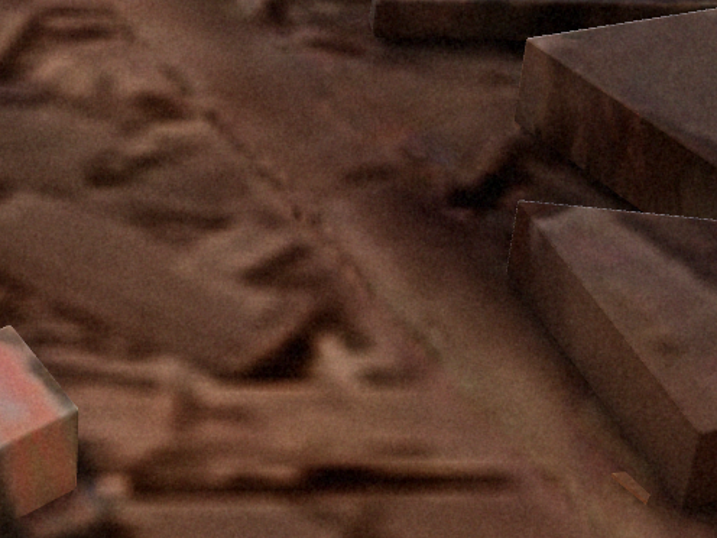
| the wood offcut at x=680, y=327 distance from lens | 0.230 m. |
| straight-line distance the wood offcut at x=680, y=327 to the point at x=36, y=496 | 0.069 m. |
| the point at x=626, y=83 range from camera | 0.268 m. |
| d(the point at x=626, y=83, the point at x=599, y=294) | 0.043 m. |
